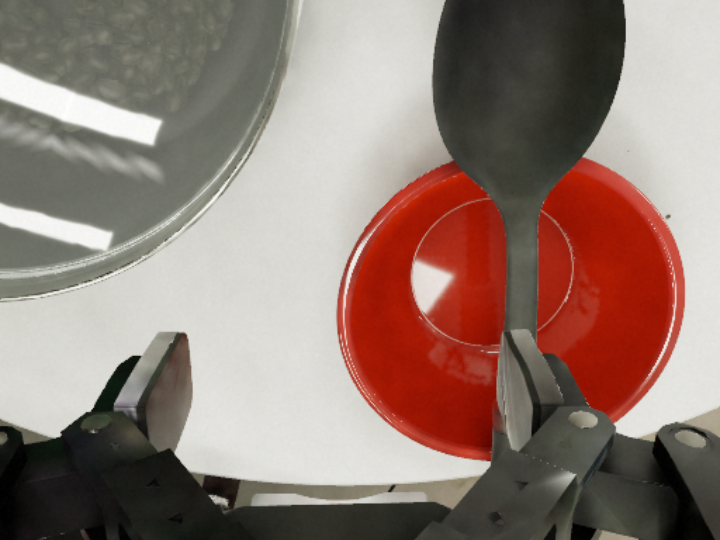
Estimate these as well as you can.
As the crow flies, the black utensil at (525, 130) to the surface at (529, 471) is 222 mm.
The z-distance from the camera to the surface at (300, 369) is 430 mm.
The surface at (384, 301) and the surface at (14, 536) are 268 mm apart.
The black utensil at (525, 130) is at a depth of 321 mm.
The camera is separated from the surface at (457, 274) by 402 mm.
Between the surface at (529, 471) and the surface at (422, 449), the one closer to the camera is the surface at (529, 471).
